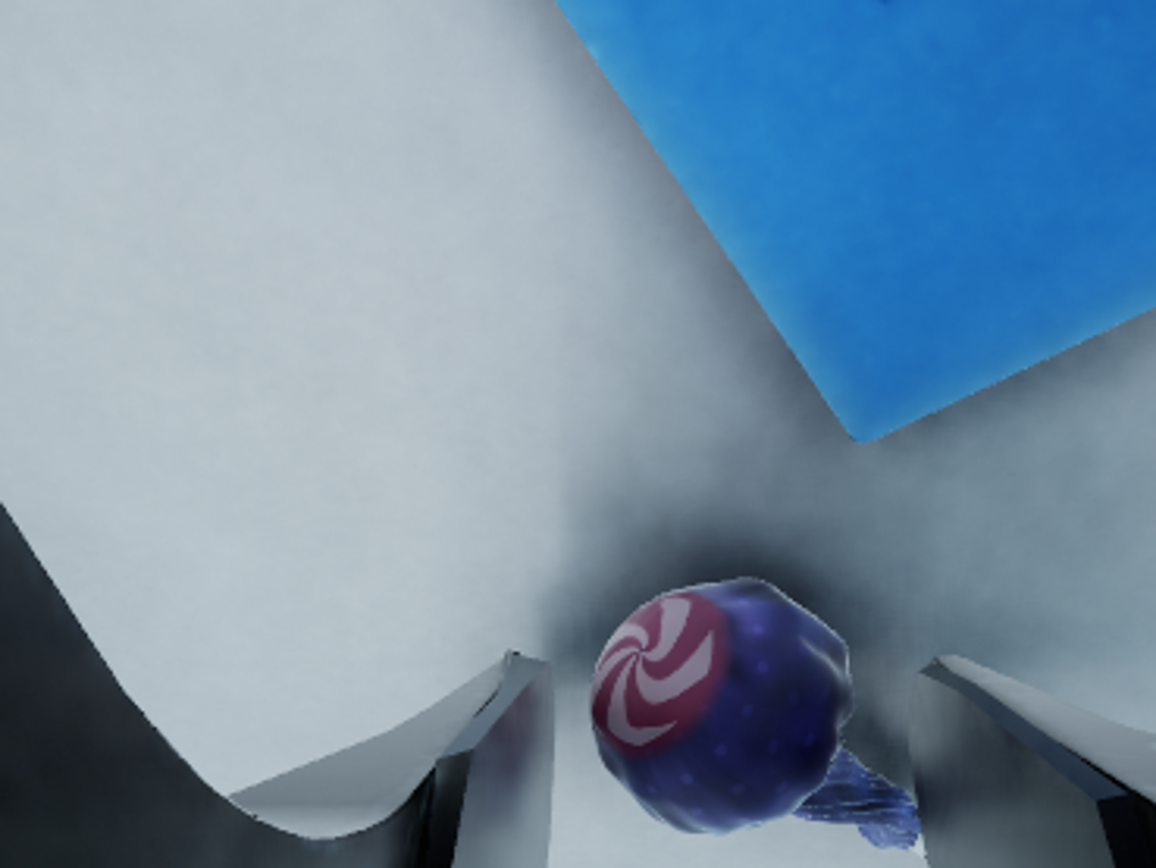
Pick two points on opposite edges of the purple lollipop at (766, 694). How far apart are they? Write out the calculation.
Real size ~ 2.4 cm
Edge pixels: (753, 826), (777, 589)
Size in the image = sqrt((777 - 753)**2 + (826 - 589)**2) = 238 px
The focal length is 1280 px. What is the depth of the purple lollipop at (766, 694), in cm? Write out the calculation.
Depth = focal length * real size / size in the image = 1280 * 2.4 / 238 = 12.9 cm
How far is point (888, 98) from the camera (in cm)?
10.1
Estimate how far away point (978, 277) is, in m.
0.11
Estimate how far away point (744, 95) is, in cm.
10.1
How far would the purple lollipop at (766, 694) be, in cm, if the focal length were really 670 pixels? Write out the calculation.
Depth = focal length * real size / size in the image = 670 * 2.4 / 238 = 6.8 cm
